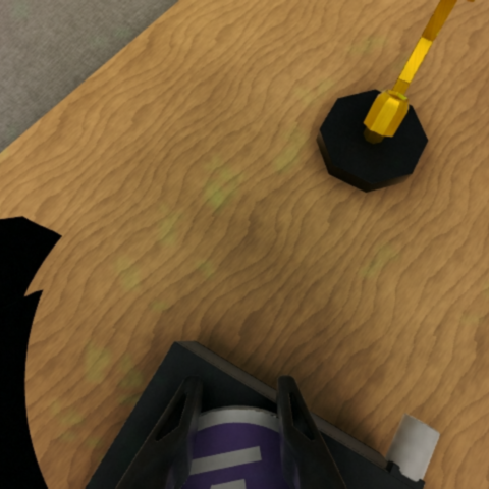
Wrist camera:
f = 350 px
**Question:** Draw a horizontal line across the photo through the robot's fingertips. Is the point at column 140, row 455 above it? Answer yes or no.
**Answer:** No

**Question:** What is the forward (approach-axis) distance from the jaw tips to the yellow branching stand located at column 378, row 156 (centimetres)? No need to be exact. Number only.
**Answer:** 7

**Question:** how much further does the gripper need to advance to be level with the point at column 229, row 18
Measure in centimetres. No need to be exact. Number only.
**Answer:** 13

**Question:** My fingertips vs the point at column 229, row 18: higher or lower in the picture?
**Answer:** Lower

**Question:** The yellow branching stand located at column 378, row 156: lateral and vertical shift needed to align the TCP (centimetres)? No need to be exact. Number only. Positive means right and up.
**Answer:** +6, +6

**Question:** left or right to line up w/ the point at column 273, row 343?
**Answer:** right

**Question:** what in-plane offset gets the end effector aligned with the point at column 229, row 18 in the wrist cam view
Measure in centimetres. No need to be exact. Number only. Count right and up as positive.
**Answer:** -1, +12

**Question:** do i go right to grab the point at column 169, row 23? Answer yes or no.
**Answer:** No

